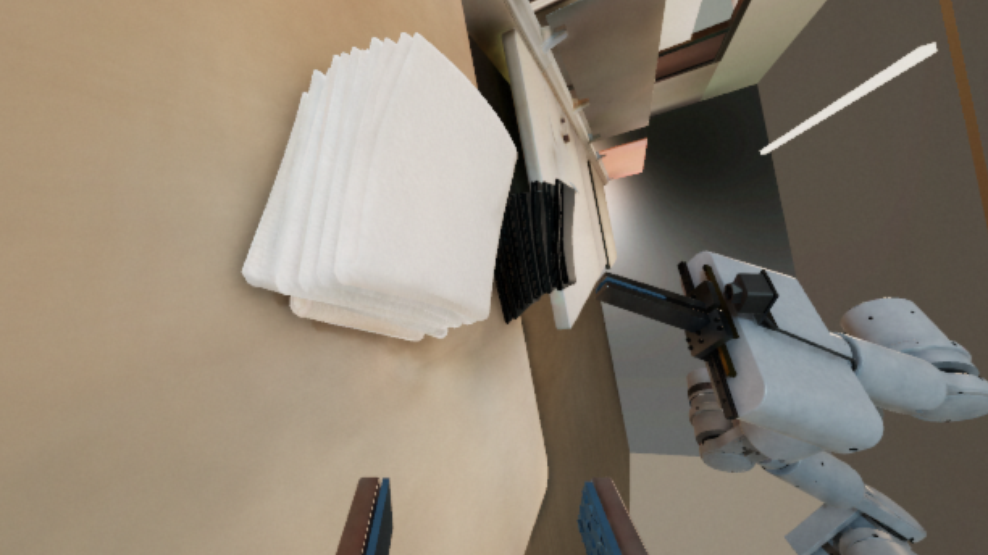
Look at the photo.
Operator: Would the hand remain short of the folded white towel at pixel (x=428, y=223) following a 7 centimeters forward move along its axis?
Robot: Yes
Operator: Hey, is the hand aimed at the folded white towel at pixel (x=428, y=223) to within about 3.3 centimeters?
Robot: No
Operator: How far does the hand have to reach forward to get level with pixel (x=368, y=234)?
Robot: 9.6 centimeters
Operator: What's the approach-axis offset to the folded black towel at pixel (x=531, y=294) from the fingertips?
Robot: 38.3 centimeters
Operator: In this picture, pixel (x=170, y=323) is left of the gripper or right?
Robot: Left
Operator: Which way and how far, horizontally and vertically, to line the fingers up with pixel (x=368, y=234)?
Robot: Left 5.2 centimeters; up 6.0 centimeters
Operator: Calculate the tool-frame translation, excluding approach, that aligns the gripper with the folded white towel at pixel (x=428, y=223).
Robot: Left 2.5 centimeters; up 5.9 centimeters
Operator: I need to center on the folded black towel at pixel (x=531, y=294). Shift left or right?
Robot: Right
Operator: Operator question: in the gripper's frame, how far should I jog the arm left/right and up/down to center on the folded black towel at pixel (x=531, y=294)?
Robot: Right 9.7 centimeters; down 9.4 centimeters
